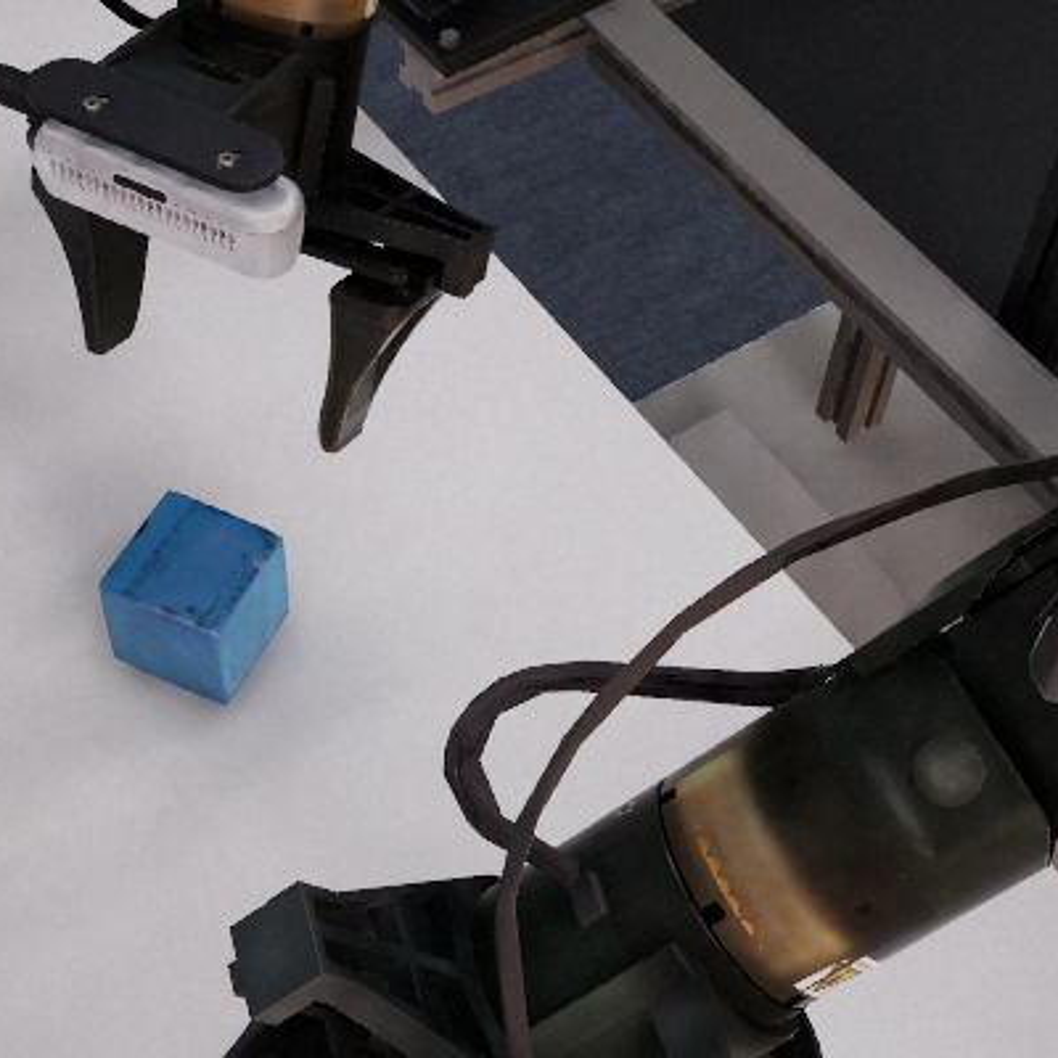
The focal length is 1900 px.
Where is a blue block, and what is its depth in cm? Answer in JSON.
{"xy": [212, 630], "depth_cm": 67.6}
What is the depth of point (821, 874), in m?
0.38
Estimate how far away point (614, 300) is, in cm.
187.6
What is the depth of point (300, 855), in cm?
68.3
